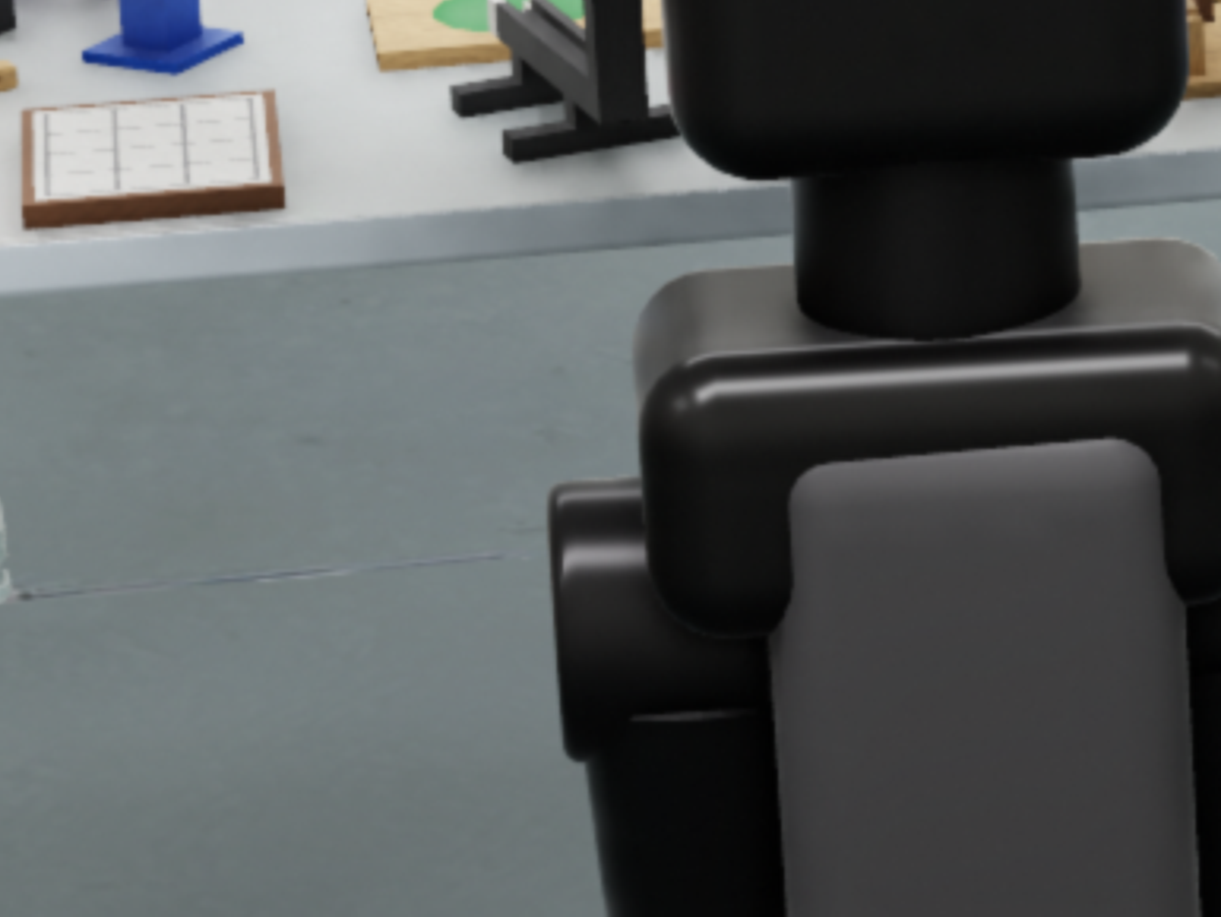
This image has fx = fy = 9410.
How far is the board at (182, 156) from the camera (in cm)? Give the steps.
Real span: about 12.0 cm
Edge pixels: (22, 169), (281, 149)
Apparent span = sqrt((281 - 22)^2 + (169 - 149)^2) = 260 px
Distance from the camera = focal length * real span / apparent span = 9410 * 12.0 / 260 = 434.3 cm
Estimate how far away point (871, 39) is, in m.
3.982
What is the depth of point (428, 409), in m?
6.120
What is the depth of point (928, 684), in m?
4.044
